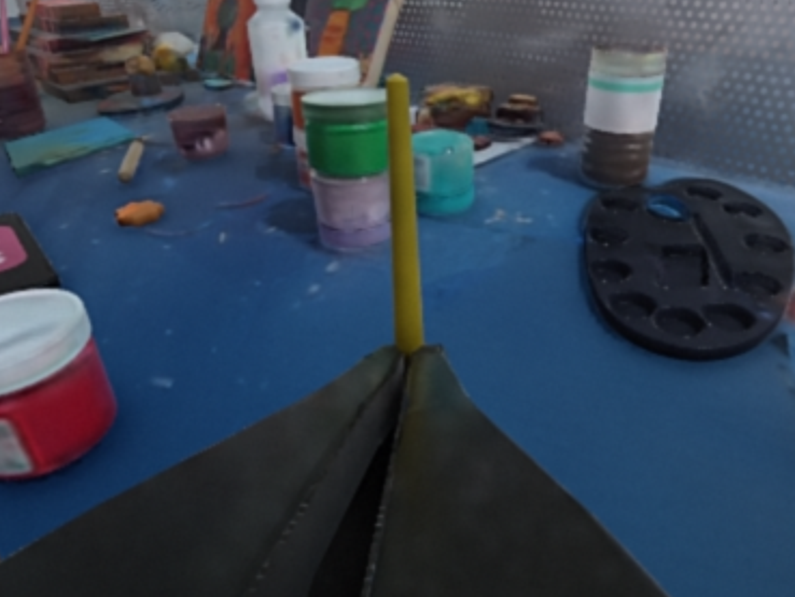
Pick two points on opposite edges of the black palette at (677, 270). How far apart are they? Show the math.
True size ≈ 13.5 cm
Edges: (583, 270), (794, 270)
Size in pixels = 794 − 583 = 211 px
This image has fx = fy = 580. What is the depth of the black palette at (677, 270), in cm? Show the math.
Depth = focal length × true size ÷ size in pixels = 580 × 13.5 ÷ 211 = 37.1 cm
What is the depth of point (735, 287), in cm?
36.9
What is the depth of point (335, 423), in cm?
6.1
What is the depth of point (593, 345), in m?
0.324
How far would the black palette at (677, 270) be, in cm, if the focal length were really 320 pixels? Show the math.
Depth = focal length × true size ÷ size in pixels = 320 × 13.5 ÷ 211 = 20.5 cm
